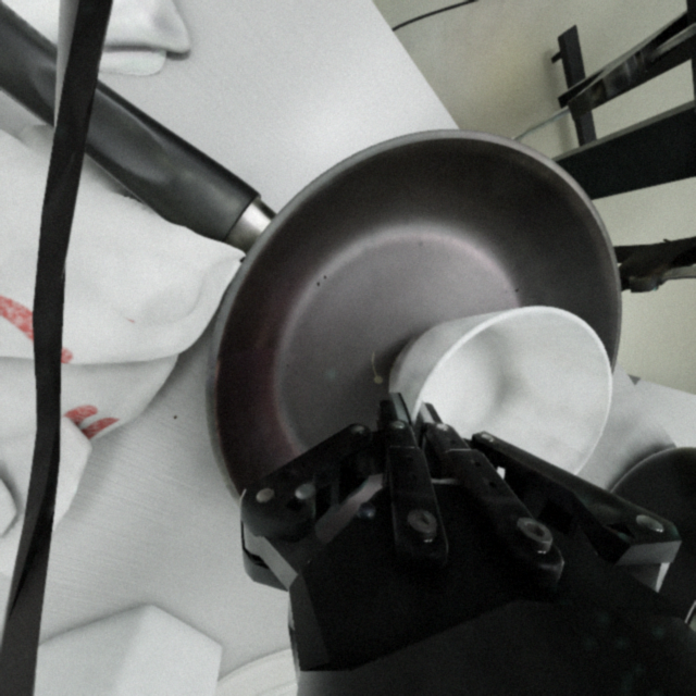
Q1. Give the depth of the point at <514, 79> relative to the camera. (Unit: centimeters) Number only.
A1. 111.1

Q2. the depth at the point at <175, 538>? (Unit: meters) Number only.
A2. 0.220

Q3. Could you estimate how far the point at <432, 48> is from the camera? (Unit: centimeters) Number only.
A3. 100.5

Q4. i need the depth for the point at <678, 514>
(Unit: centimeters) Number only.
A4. 29.6

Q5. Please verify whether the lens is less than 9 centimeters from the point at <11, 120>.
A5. No

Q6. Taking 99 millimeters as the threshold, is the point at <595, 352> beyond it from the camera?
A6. Yes

